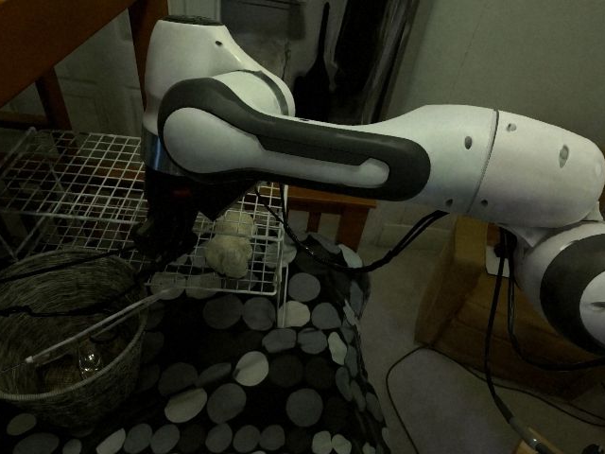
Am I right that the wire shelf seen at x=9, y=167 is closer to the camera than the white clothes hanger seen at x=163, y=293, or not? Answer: nope
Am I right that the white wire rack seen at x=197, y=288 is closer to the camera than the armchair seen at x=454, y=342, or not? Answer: yep
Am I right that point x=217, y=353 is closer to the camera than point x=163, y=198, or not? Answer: nope
